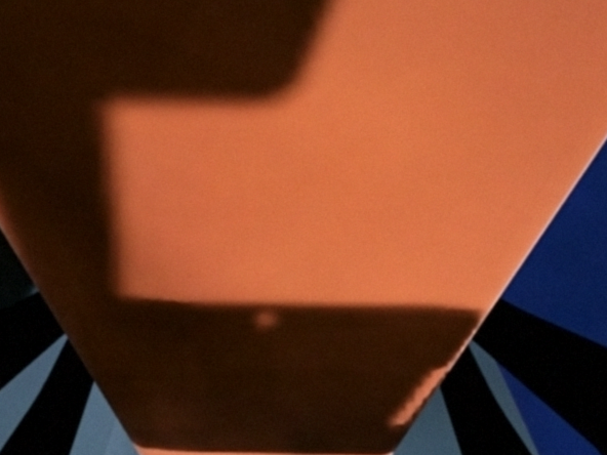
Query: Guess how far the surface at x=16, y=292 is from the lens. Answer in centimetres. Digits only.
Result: 13
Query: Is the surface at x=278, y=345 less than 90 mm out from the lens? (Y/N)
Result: Y
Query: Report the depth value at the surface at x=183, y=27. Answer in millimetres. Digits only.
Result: 28
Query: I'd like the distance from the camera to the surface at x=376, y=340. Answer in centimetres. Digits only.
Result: 7
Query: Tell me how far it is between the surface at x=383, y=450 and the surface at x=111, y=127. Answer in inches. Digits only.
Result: 4
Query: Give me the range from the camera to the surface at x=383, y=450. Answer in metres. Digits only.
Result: 0.11
